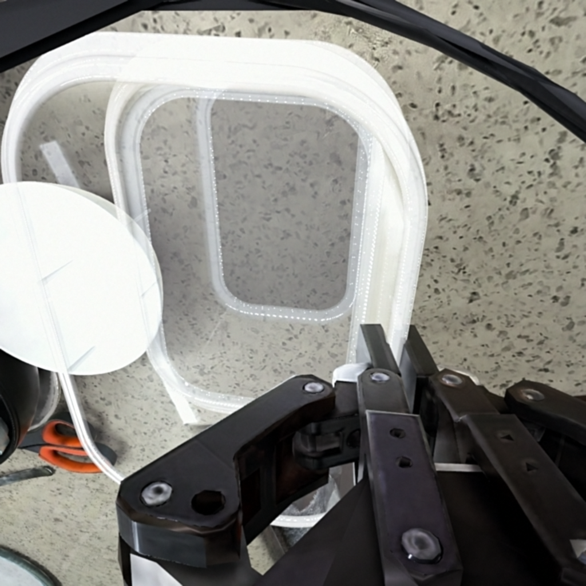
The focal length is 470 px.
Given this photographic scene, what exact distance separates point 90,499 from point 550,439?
505mm

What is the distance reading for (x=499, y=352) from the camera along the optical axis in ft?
1.06

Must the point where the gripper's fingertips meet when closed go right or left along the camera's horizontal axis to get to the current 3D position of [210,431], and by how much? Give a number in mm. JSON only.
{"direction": "left", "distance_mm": 51}

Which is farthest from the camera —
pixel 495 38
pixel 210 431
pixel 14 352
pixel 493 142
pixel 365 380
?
pixel 14 352

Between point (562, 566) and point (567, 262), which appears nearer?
point (562, 566)

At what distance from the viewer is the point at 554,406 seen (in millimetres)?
114

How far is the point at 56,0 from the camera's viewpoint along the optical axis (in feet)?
0.19

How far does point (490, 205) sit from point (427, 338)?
3.96 inches

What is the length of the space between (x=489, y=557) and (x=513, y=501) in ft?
0.04

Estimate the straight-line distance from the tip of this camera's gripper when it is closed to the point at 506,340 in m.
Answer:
0.18

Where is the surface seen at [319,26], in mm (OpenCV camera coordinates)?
(13, -133, 235)

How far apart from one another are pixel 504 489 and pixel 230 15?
0.800ft

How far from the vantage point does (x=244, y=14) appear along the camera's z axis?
0.780ft

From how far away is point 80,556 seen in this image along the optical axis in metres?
0.57

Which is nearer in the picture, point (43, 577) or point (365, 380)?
point (365, 380)

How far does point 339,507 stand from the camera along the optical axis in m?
0.09

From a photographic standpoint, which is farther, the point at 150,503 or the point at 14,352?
the point at 14,352

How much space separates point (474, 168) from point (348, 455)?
0.20 m

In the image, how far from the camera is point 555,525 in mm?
75

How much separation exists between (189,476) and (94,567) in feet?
2.05

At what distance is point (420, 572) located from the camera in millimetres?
66

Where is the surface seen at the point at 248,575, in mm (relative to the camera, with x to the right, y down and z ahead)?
(-8, 48, 80)

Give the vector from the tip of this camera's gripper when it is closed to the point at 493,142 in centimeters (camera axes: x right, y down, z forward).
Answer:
(7.4, -10.0, 8.0)

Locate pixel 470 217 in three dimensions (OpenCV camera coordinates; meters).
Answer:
(0.103, -0.044, 0.275)

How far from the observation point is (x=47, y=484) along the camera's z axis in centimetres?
49.9

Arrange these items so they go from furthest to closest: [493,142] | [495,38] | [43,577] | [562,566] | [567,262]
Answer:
1. [43,577]
2. [567,262]
3. [493,142]
4. [495,38]
5. [562,566]

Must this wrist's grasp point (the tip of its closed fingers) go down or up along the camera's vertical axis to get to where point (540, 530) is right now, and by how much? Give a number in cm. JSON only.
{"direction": "down", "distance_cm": 1.7}
